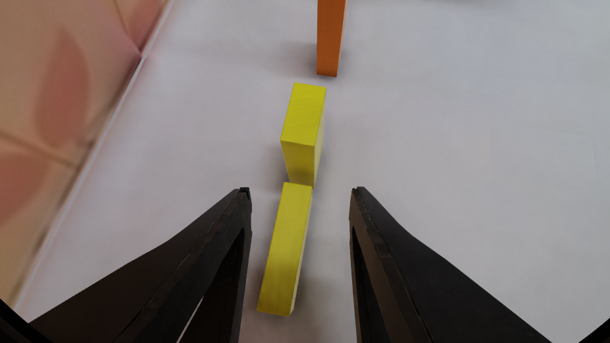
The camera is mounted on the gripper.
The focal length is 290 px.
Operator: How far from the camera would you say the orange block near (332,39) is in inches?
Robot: 6.6 in
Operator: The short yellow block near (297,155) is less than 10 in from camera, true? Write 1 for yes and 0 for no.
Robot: 1
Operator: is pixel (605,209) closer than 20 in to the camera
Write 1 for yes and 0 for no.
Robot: 1
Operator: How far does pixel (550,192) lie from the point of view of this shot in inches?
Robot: 6.6 in
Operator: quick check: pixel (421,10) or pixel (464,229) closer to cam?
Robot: pixel (464,229)
